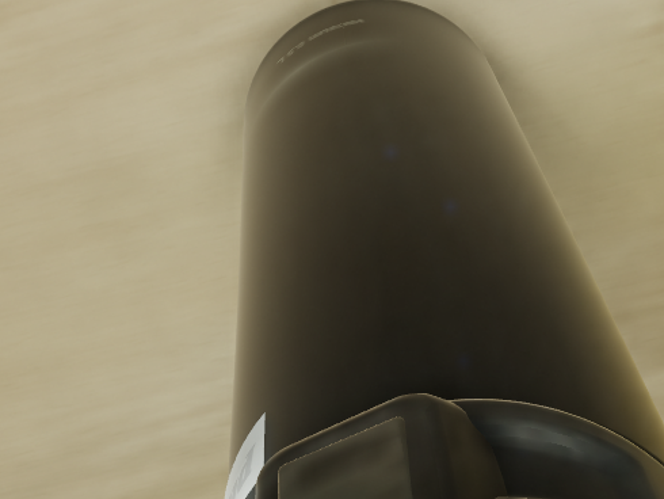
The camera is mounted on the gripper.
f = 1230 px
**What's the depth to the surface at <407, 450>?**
12.7 cm.

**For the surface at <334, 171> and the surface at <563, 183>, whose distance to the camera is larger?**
The surface at <563, 183>.

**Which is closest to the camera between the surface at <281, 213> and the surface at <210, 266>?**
The surface at <281, 213>.

